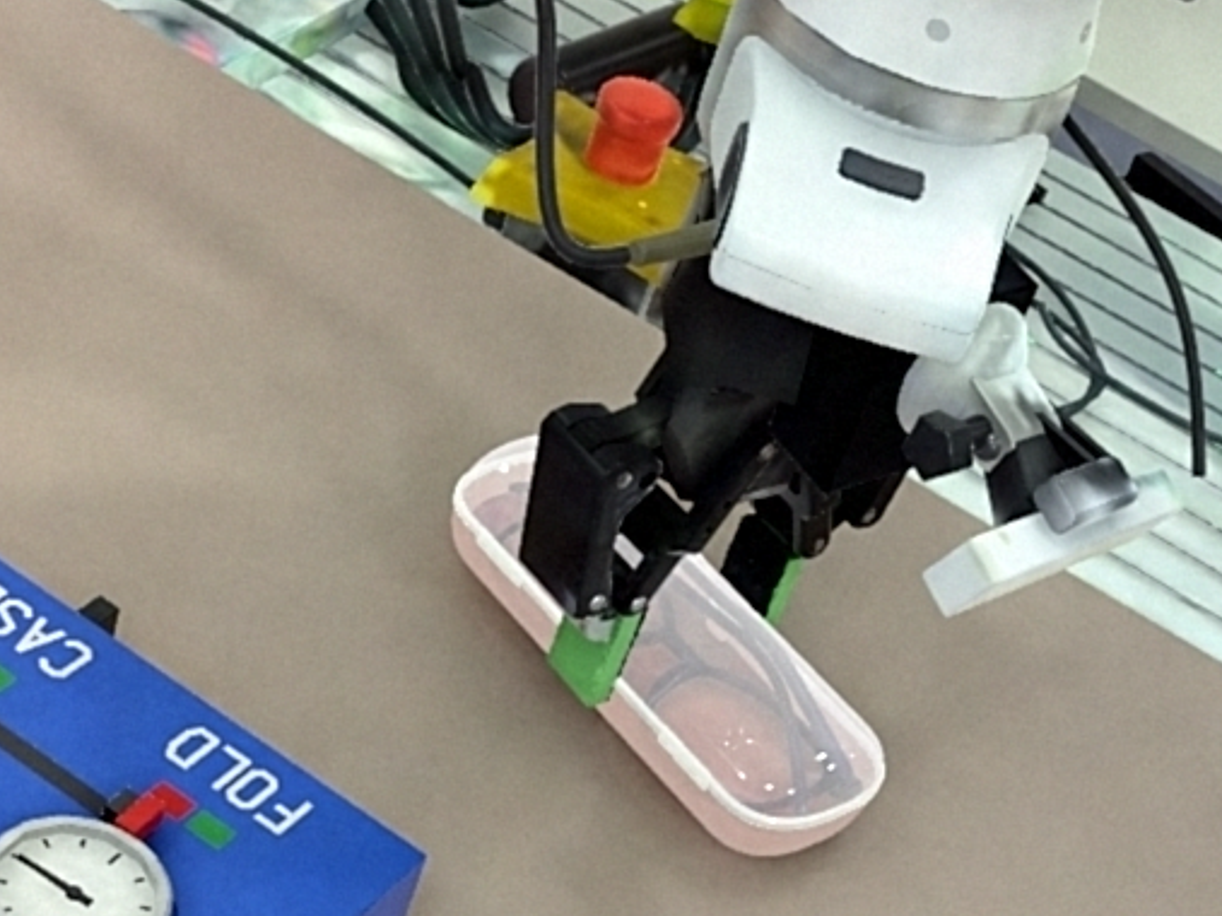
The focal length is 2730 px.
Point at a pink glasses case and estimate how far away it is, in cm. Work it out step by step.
Pixel: (774, 784)
Edge pixels: (667, 786), (799, 656)
Size in pixels = √((799 − 667)² + (786 − 656)²) = 185 px
Real size ≈ 5.6 cm
Depth = focal length × real size ÷ size in pixels = 2730 × 5.6 ÷ 185 = 82.6 cm
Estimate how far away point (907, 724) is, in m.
0.859
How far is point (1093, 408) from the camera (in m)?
1.292
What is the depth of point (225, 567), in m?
0.817
